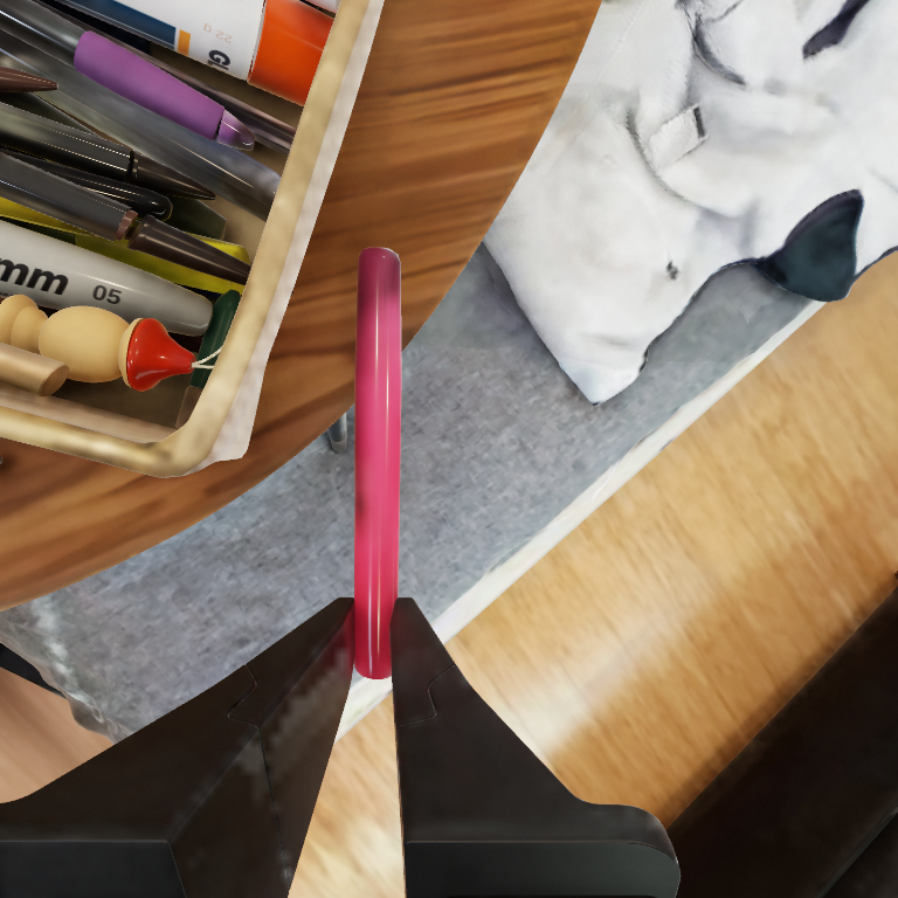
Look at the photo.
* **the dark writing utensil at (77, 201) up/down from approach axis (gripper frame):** up by 8.4 cm
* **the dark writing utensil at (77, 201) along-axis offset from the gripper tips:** 4.3 cm
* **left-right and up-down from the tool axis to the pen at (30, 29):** left by 8.4 cm, up by 12.2 cm
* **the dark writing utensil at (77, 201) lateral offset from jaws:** left by 7.2 cm
